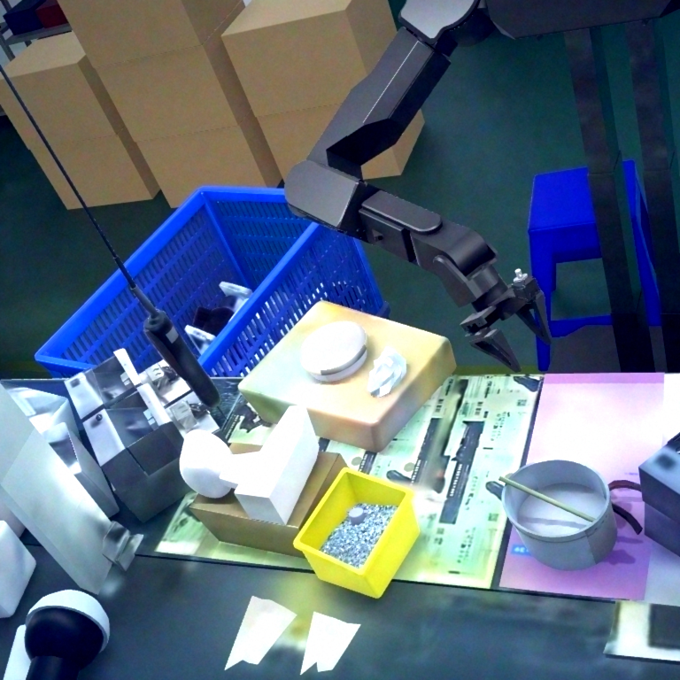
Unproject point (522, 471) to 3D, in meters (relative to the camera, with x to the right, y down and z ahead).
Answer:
(0.242, 0.174, 1.161)

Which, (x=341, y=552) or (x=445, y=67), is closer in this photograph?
(x=341, y=552)

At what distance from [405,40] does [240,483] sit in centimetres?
70.9

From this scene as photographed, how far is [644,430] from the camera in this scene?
125.3cm

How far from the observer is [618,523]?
3.788 feet

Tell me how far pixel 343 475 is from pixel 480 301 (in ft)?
1.041

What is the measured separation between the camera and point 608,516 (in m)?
1.090

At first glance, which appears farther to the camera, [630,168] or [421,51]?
[630,168]

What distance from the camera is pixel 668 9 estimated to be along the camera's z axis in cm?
118.0

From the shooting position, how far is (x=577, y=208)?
89.20 inches

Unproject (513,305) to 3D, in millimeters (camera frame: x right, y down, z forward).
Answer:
(241, -49, 1222)

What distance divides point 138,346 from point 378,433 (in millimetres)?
1100

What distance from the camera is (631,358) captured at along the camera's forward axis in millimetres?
1808

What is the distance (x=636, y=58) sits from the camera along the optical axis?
1.370 meters

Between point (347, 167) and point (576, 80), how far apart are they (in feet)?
1.314

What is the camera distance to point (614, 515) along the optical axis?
3.699 ft

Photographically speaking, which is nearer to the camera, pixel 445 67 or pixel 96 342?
pixel 445 67
